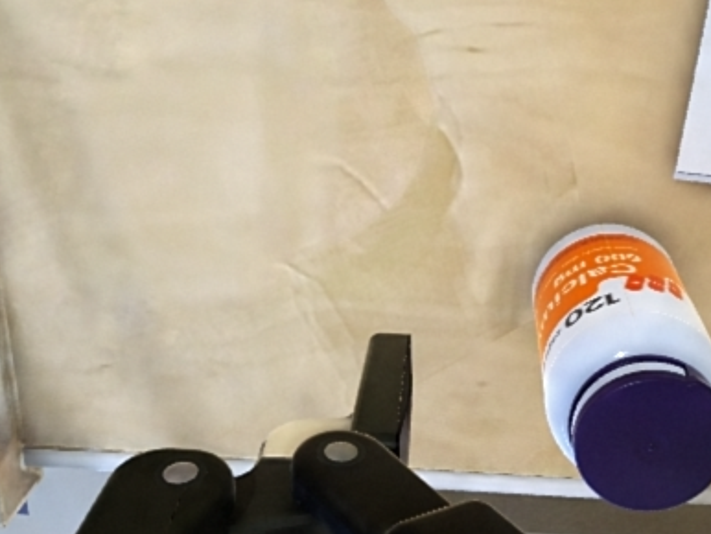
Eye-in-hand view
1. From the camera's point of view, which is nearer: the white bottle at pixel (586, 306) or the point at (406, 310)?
white bottle at pixel (586, 306)
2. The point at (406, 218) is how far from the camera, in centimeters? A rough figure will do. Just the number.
33
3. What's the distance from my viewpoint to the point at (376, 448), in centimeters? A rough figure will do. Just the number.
12
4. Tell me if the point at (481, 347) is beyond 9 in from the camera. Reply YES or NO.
YES.
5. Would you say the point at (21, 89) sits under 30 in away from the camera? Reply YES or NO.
YES.
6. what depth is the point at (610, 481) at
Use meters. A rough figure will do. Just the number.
0.23
